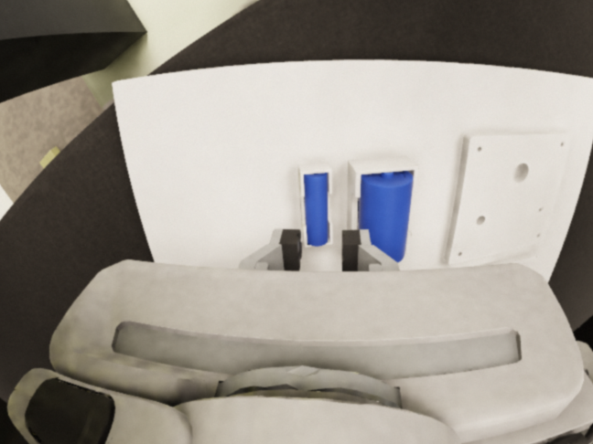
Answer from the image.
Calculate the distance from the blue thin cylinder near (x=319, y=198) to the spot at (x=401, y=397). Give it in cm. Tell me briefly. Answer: Straight line: 13.5 cm.
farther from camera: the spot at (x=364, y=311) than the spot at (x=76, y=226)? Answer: nope
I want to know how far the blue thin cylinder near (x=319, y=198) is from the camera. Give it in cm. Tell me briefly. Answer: 20.3 cm or so.
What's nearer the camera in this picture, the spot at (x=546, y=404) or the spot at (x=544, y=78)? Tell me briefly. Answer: The spot at (x=546, y=404) is nearer.
